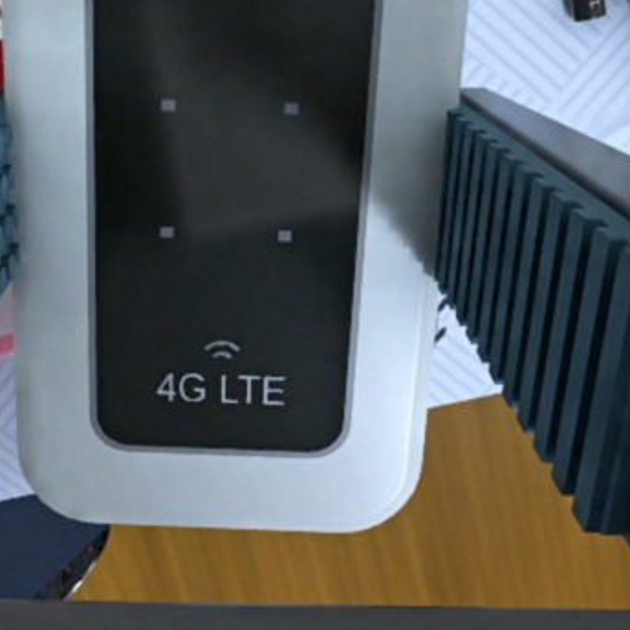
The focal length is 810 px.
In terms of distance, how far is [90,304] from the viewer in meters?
0.104

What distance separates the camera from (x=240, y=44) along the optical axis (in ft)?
0.310

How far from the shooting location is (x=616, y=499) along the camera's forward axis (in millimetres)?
63

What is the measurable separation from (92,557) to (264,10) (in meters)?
1.011

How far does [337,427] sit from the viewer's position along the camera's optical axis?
0.370 feet

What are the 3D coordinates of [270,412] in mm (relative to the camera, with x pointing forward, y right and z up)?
(111, -6, -13)

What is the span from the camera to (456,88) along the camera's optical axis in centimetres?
10.0

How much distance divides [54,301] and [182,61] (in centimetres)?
3.5

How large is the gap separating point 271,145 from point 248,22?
0.015 metres

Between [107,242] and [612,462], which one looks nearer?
[612,462]

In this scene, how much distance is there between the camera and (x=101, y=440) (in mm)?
110

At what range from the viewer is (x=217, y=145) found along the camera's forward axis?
3.87 inches

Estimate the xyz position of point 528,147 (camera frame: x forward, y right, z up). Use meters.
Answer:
(0.083, 0.021, 0.017)

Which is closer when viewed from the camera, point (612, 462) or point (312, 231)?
point (612, 462)

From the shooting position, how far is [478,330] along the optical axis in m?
0.091

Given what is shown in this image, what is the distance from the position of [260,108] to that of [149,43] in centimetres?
1.6
